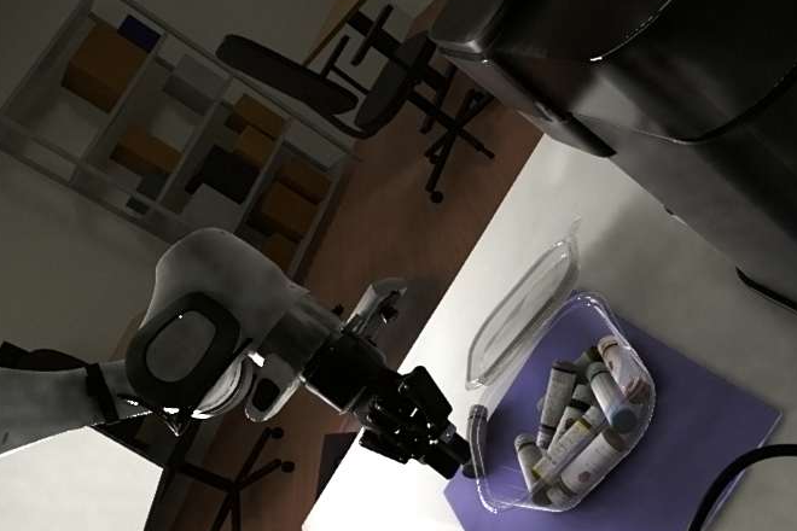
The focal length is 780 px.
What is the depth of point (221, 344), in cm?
72.6
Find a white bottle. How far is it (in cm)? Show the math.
Location: (568, 375)
Opposite edges: (550, 434), (566, 360)
Size in the image = √((566 - 550)² + (434 - 360)²) = 76 px
Actual size ≈ 6.7 cm
Distance from the camera = focal length × actual size / size in the image = 780 × 6.7 / 76 = 68.8 cm
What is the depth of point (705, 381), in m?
0.60
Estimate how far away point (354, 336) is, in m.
0.78
